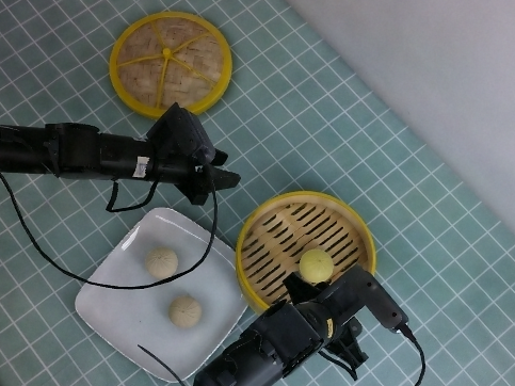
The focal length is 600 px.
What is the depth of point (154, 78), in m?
1.077
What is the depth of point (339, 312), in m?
0.711
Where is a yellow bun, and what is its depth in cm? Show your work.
Position in the image: (319, 266)
Edge pixels: (299, 266), (333, 266)
Apparent size = 333 − 299 = 34 px
Physical size ≈ 5.3 cm
Depth = focal length × physical size ÷ apparent size = 600 × 5.3 ÷ 34 = 93.5 cm
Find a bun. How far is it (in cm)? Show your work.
Position in the image: (189, 307)
Edge pixels: (168, 311), (201, 311)
Apparent size = 201 − 168 = 33 px
Physical size ≈ 5.0 cm
Depth = focal length × physical size ÷ apparent size = 600 × 5.0 ÷ 33 = 90.9 cm
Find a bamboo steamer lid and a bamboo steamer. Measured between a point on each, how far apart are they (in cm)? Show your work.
Bamboo steamer lid: at (155, 70), depth ≈ 107.7 cm
Bamboo steamer: at (361, 236), depth ≈ 100.0 cm
Offset in the image plane ≈ 46.9 cm
Depth offset = 107.7 − 100.0 = 7.7 cm
Total distance = √(offset in the image plane² + depth offset²) = √(46.9² + 7.7²) = 47.5 cm
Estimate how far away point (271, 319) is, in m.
0.601
